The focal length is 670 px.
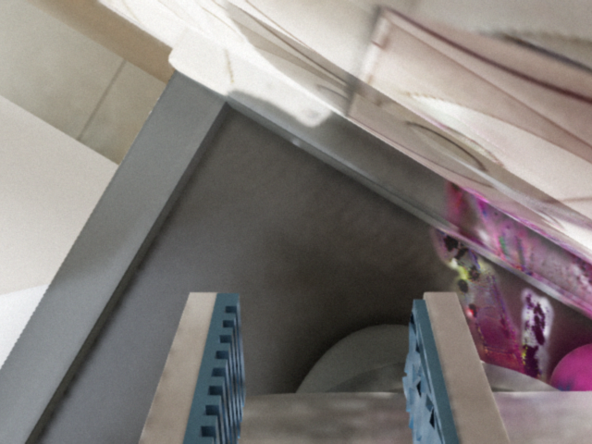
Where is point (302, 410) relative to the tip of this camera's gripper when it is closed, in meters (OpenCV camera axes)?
(-0.003, 0.029, 0.058)

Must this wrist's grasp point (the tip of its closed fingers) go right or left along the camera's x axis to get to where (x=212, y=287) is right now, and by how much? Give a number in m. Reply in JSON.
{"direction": "left", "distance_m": 0.058}

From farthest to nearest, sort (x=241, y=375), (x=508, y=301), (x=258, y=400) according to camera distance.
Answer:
1. (x=508, y=301)
2. (x=258, y=400)
3. (x=241, y=375)

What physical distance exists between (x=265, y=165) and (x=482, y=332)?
17.3 cm

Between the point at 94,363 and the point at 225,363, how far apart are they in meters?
0.349

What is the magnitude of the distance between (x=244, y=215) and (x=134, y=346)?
10.9 centimetres

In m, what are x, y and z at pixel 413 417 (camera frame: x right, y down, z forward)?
(0.021, 0.035, 0.120)

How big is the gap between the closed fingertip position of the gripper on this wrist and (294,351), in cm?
30.2

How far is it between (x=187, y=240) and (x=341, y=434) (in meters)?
0.287

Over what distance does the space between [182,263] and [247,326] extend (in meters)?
0.058

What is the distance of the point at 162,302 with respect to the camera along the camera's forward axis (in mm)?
425

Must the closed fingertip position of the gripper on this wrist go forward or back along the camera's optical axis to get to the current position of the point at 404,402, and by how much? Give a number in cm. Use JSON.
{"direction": "forward", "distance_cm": 7.9}

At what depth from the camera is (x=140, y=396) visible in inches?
16.78

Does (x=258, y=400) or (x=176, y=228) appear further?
(x=176, y=228)

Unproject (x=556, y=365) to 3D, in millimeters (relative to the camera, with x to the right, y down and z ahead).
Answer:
(165, 91, 418)

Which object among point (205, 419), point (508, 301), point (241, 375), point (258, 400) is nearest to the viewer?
point (205, 419)

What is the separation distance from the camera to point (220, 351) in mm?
108

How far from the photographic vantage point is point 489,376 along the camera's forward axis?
0.250 metres

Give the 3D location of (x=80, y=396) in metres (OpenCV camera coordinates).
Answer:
(-0.136, 0.110, 0.427)

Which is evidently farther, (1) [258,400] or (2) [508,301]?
(2) [508,301]

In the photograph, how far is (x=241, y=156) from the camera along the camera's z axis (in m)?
0.422

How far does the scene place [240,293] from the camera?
423 mm

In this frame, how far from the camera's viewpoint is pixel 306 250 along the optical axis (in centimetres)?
42.2

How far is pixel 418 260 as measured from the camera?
0.420 meters

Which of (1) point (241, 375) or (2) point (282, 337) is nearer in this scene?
(1) point (241, 375)

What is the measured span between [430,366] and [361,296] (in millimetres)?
318

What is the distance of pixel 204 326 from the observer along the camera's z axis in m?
0.113
